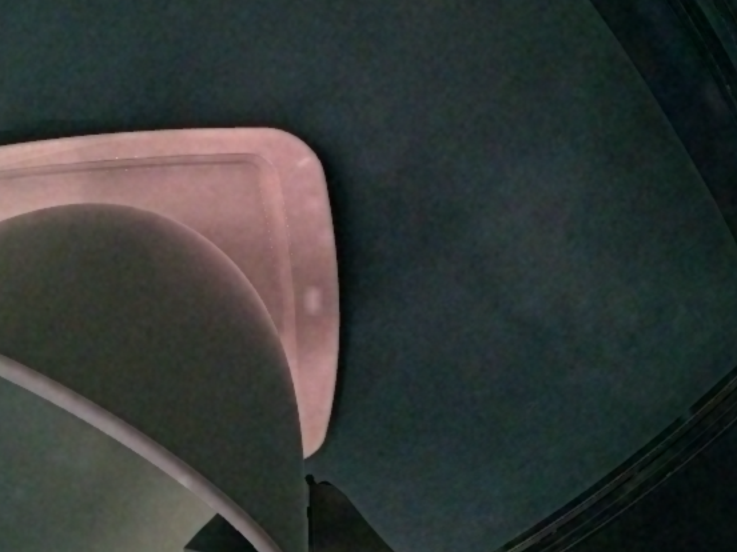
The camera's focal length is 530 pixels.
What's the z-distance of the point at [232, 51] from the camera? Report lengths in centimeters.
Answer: 16.3
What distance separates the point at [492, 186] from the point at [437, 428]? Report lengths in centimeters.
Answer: 11.6
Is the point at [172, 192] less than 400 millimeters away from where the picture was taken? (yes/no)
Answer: Yes
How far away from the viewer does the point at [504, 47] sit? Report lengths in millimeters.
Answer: 170
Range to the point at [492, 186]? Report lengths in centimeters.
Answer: 19.2
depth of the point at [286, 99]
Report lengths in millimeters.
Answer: 172
